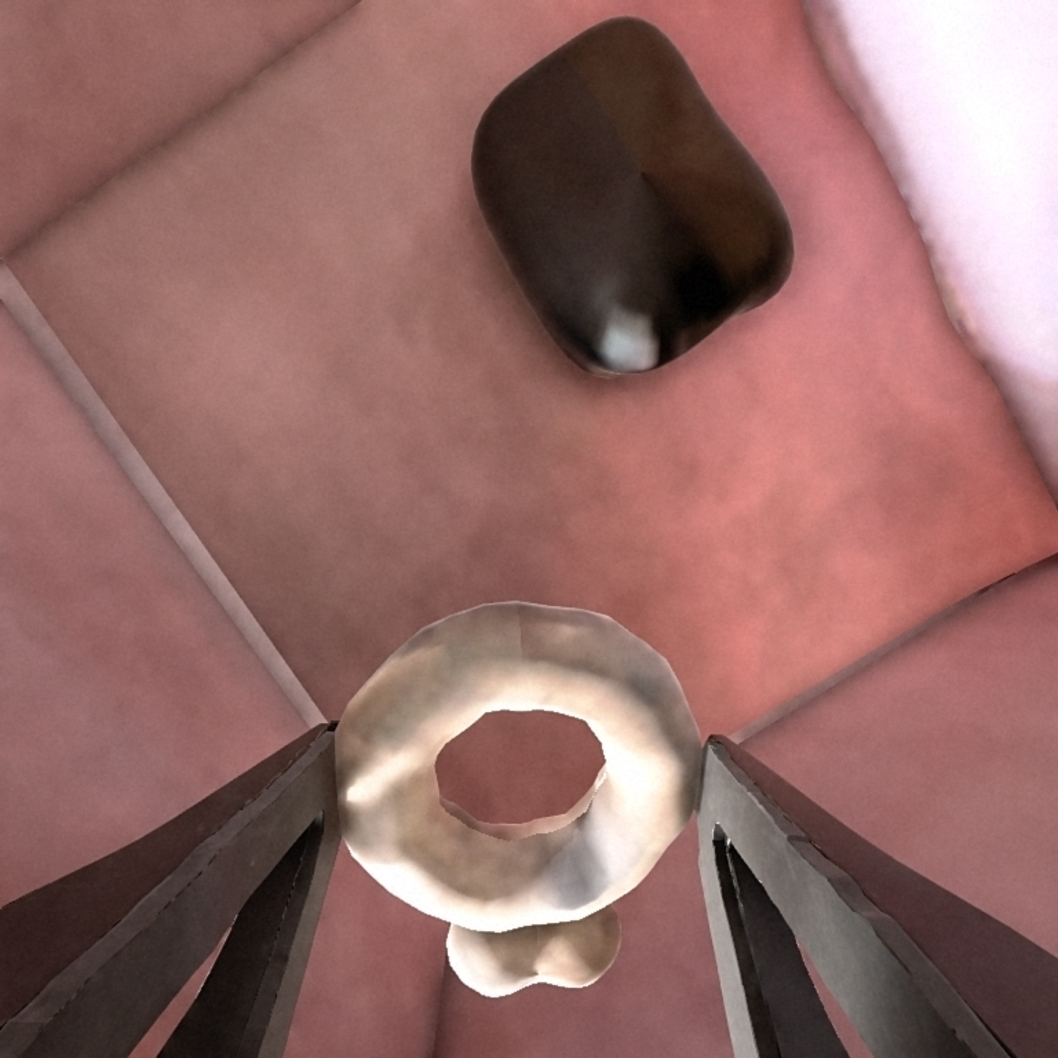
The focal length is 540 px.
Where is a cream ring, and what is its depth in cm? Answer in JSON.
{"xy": [586, 661], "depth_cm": 8.0}
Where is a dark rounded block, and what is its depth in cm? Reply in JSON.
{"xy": [588, 188], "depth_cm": 15.1}
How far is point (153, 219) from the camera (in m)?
0.191
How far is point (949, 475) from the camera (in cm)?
20.5
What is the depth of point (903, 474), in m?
0.206
